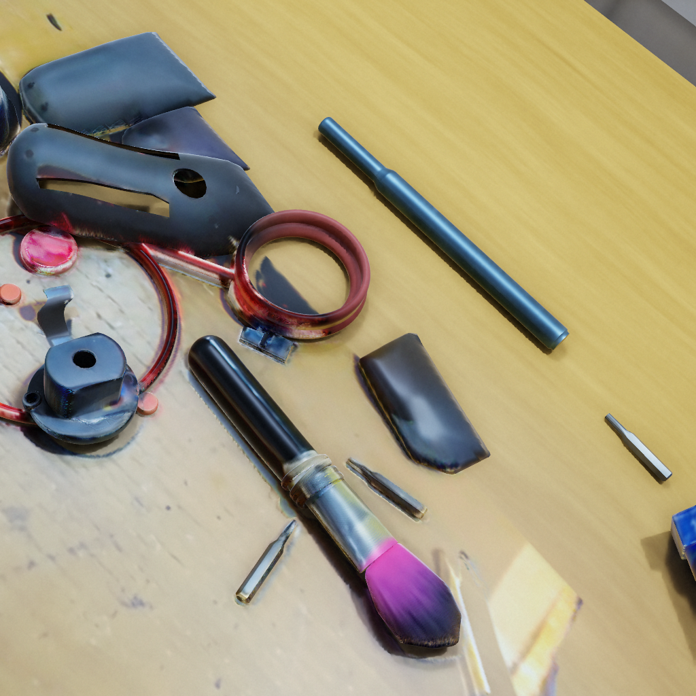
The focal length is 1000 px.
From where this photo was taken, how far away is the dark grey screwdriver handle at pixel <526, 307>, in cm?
Around 33.9cm.
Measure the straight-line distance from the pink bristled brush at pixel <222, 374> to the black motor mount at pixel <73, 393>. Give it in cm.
They're about 4.6cm apart.
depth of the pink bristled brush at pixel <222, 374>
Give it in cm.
Estimated at 29.4cm.
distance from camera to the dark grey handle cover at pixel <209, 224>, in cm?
That's 32.0cm.
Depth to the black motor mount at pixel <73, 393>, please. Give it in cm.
26.7cm, roughly.
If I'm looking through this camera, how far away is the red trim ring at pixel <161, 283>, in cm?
The red trim ring at pixel <161, 283> sits about 31.4cm away.
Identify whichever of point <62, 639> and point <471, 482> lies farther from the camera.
Point <471, 482> is more distant.
